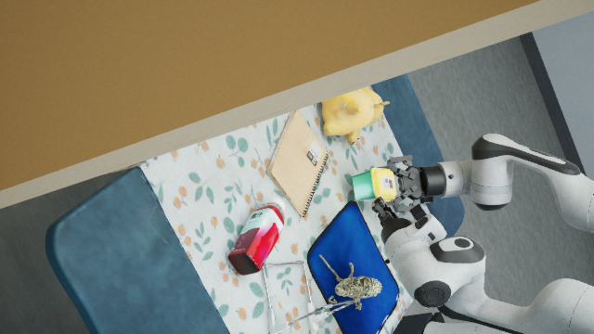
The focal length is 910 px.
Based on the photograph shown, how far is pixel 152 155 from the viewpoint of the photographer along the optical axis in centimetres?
102.2

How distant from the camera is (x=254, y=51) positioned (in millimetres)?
939

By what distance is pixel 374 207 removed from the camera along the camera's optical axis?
6.411 feet

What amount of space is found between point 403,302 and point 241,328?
0.639 metres

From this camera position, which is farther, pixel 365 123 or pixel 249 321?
pixel 365 123

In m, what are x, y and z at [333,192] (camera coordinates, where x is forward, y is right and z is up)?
(2.156, 0.087, -0.061)

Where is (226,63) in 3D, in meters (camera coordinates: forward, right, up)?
(0.962, -0.074, 0.110)

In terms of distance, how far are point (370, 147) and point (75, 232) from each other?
101.7cm

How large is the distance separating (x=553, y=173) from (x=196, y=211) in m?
0.824

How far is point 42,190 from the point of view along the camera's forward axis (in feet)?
3.735

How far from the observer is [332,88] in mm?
877

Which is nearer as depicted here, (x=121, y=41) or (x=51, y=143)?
(x=121, y=41)

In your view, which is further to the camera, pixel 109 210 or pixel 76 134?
pixel 109 210

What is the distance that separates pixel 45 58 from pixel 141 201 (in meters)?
0.534

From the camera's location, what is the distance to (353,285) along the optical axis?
2.037m

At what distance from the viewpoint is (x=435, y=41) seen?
2.660 ft

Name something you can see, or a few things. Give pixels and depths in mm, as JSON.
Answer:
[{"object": "box", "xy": [363, 190], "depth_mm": 2139}, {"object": "metal rack", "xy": [314, 328], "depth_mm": 1956}, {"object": "red juice bottle", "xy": [260, 224], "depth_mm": 1818}, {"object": "brown spiral notebook", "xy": [301, 151], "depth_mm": 2070}, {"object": "yellow plush toy", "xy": [362, 108], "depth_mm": 2148}]

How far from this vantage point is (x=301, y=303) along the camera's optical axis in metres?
1.957
